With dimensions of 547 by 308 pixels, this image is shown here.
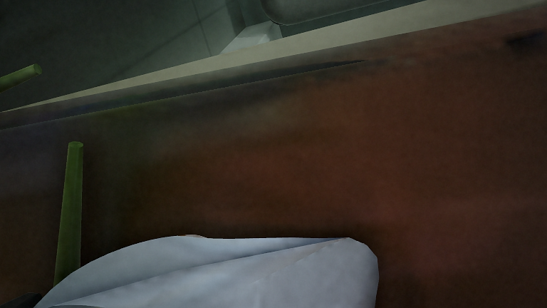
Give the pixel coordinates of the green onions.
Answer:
(25,75)

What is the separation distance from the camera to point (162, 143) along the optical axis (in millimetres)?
111

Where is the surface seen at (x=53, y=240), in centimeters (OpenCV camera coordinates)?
(-5.2, 2.0, 12.5)

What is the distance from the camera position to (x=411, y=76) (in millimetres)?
99

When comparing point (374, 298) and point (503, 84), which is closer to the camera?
point (503, 84)

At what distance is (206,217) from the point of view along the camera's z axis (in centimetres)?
11.7

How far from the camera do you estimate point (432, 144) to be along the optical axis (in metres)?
0.104

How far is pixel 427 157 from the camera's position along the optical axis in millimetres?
105

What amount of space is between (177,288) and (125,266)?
0.046 ft

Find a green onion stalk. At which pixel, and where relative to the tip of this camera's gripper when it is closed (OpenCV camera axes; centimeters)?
[75, 152], offset (-3.1, -3.9, -1.1)

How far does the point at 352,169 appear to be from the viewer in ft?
0.355

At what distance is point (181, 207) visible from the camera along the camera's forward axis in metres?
0.117

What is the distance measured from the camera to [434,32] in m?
0.112

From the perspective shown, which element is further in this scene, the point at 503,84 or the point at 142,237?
the point at 142,237

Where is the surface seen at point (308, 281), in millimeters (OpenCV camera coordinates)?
(7, 25, 102)

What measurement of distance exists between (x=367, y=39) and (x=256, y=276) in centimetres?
6.5

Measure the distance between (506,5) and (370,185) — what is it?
2.11 inches
